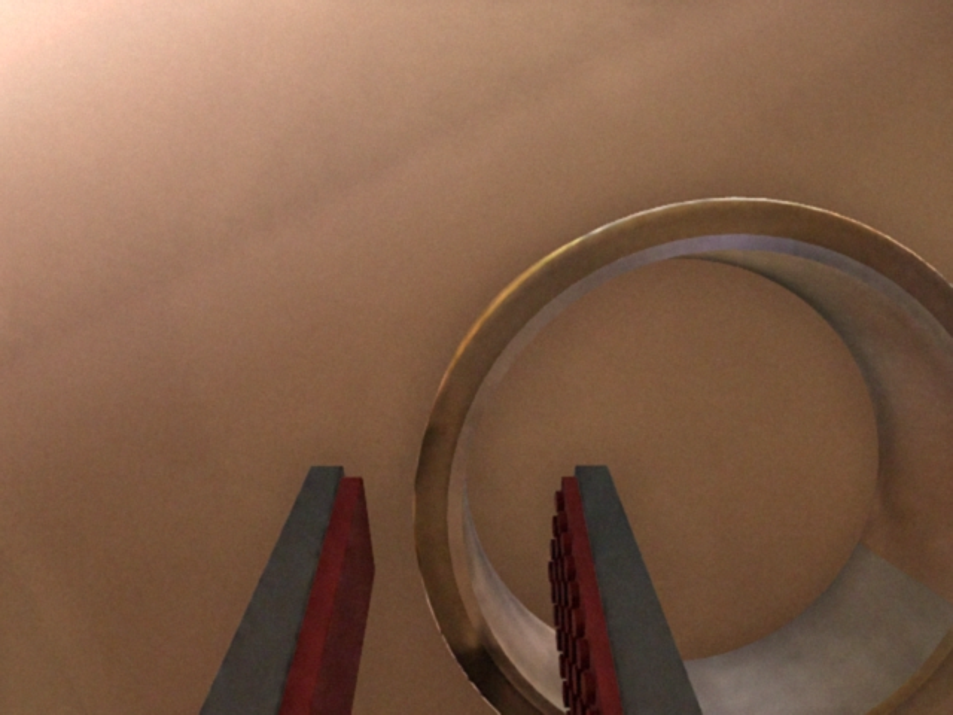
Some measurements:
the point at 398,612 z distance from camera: 11.3 centimeters
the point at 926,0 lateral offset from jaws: 7.6 centimeters to the right
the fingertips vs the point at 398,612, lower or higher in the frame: Higher
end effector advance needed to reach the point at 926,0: 5.1 centimeters
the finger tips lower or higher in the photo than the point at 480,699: Higher
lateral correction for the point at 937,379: Right
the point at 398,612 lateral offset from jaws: 1.2 centimeters to the left
